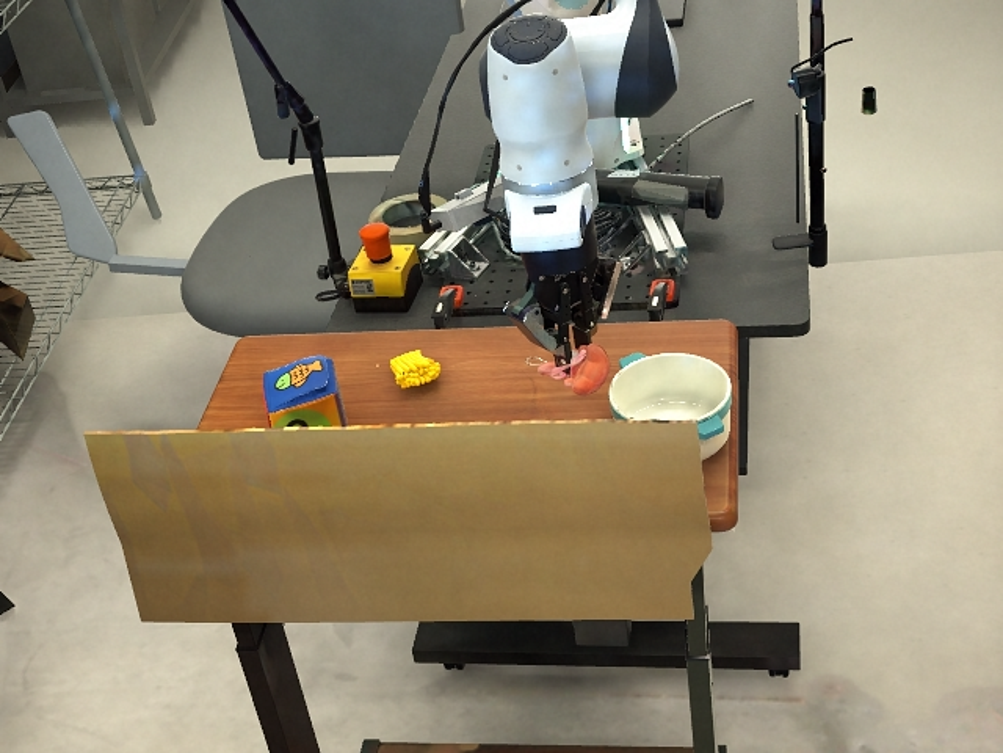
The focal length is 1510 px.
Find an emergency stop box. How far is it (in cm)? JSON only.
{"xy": [378, 267], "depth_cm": 191.0}
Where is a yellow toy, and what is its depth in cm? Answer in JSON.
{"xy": [416, 363], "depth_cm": 170.3}
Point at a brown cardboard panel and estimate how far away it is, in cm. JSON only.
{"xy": [271, 488], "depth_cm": 145.3}
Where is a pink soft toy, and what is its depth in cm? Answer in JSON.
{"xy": [586, 377], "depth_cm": 149.9}
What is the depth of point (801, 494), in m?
2.613
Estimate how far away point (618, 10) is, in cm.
141.5
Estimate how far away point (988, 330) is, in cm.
293.3
